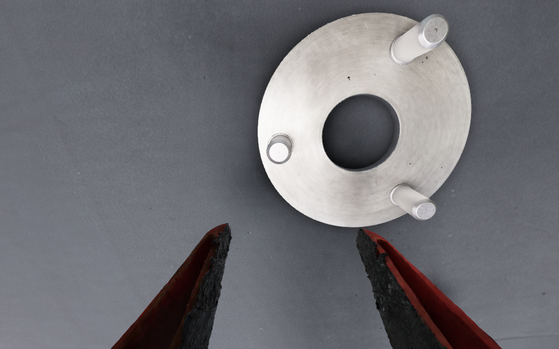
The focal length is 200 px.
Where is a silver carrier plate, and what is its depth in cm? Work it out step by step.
Location: (323, 67)
Edges: (364, 13), (364, 226)
Span in pixels = 226 − 13 = 213 px
True span ≈ 13.7 cm
Depth = focal length × true span / span in pixels = 200 × 13.7 / 213 = 12.9 cm
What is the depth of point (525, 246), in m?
0.157
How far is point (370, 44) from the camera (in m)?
0.117
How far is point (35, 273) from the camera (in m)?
0.183
